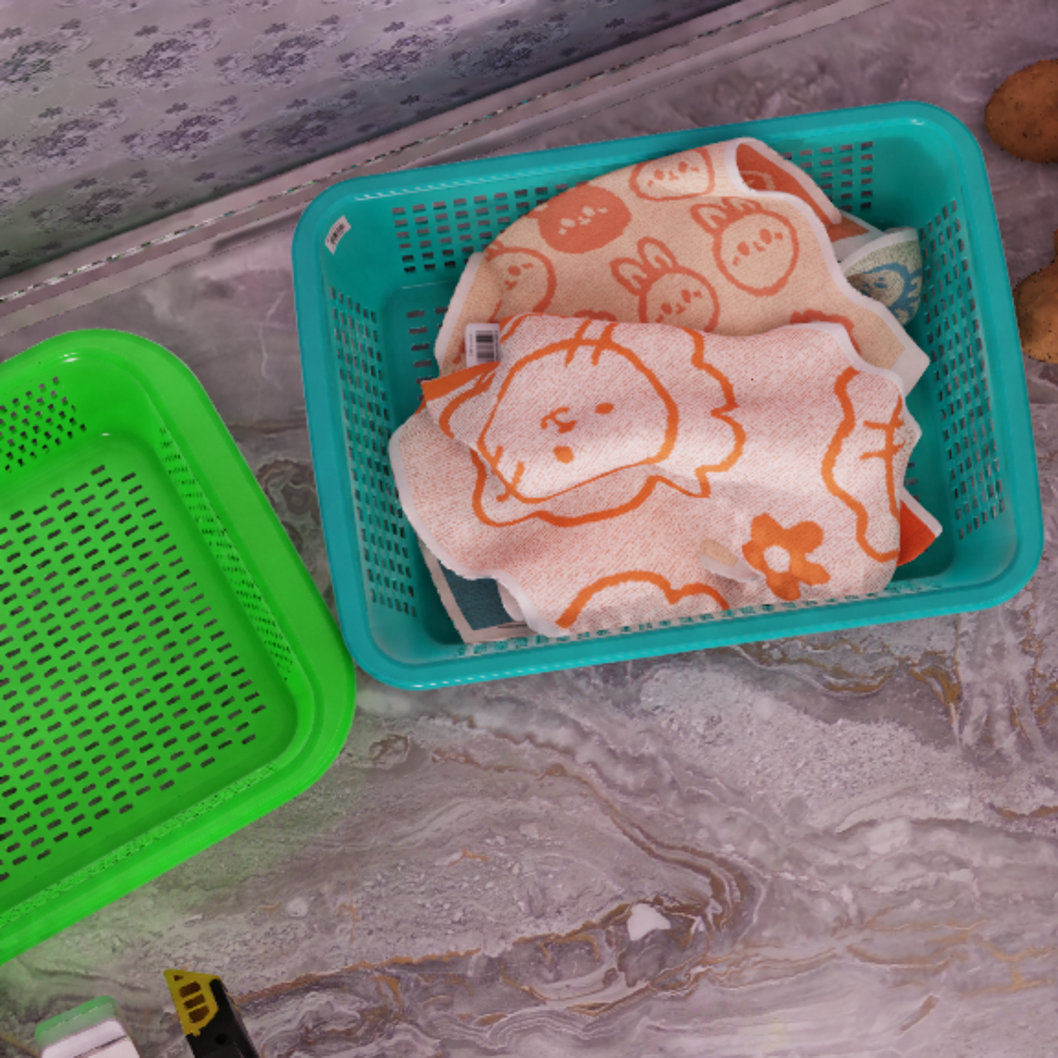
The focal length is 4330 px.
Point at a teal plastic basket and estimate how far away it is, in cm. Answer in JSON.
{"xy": [1011, 548], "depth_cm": 217.2}
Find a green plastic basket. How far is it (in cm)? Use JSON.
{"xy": [232, 533], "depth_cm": 216.9}
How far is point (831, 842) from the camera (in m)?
2.242
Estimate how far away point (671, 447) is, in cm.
216.1
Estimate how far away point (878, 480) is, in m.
2.177
